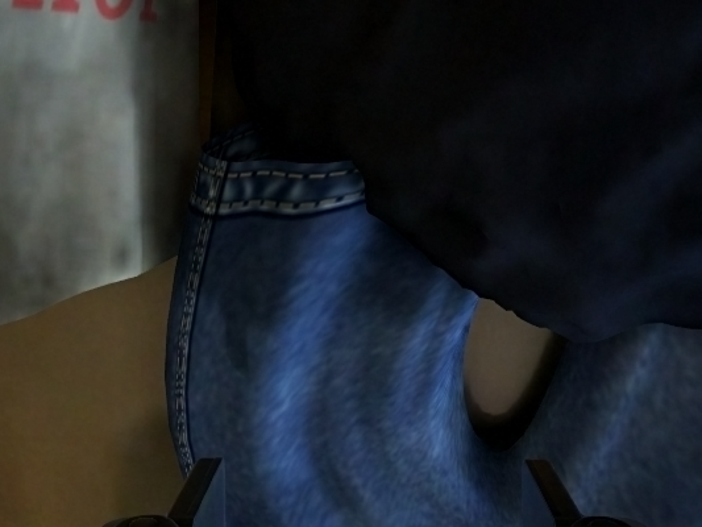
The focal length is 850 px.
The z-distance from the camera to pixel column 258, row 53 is 231 mm.
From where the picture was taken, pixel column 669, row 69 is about 175 mm away.
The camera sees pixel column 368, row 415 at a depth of 245 mm.
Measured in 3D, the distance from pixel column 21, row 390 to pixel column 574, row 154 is 212 mm.
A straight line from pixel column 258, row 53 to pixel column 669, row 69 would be 108 mm long.
